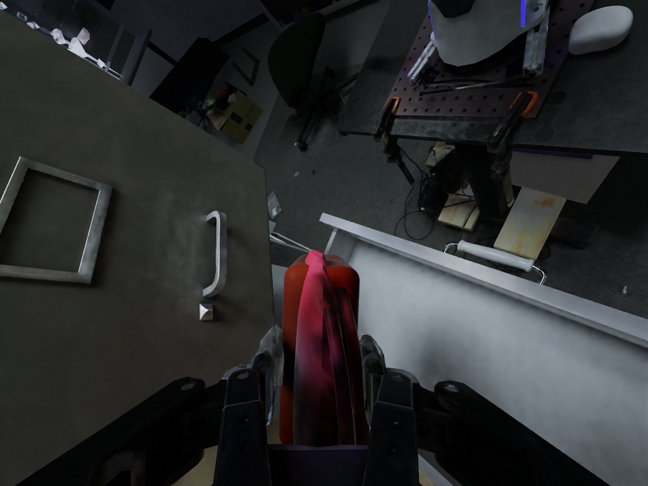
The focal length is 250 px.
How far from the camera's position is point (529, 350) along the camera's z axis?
36.3 cm

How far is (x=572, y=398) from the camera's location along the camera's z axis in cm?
32.8

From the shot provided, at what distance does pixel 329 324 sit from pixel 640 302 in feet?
3.97

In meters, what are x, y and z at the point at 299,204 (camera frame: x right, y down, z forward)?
(-0.188, -0.288, 1.877)

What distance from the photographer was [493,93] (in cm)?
44.6

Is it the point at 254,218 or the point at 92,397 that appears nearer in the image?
the point at 92,397

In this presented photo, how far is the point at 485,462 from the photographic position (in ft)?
0.27

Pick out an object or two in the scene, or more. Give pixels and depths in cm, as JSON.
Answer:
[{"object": "chair", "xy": [293, 41], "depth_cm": 155.8}]

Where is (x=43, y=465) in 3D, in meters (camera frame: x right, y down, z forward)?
(-0.161, 0.128, 0.144)

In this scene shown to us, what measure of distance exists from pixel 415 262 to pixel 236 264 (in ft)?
1.14

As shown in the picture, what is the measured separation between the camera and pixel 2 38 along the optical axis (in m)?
0.20

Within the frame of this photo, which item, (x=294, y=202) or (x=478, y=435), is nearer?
(x=478, y=435)

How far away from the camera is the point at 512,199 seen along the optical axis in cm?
57.9

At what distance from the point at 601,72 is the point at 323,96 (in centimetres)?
169.0

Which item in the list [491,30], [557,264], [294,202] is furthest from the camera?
[294,202]

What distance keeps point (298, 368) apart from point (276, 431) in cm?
40.4

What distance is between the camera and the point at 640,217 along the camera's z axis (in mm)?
828

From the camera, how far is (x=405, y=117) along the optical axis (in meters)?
0.56
